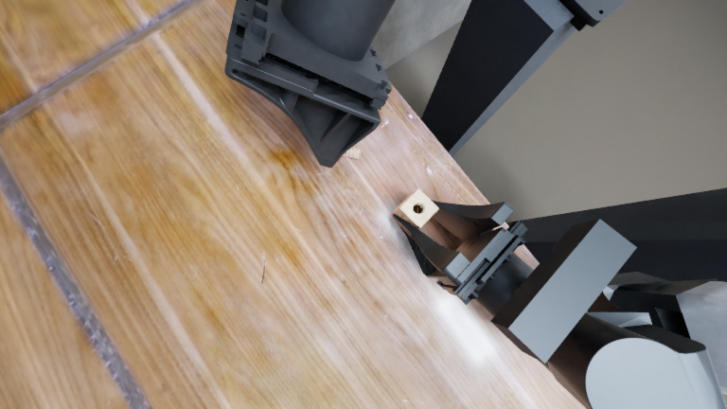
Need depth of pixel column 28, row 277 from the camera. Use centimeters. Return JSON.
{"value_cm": 33.3}

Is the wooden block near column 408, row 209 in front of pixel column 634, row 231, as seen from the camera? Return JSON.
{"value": true}

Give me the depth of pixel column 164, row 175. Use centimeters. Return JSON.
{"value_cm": 35.0}

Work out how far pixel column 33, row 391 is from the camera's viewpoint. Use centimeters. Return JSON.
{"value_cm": 31.4}

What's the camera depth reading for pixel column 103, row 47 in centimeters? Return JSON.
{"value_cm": 37.9}

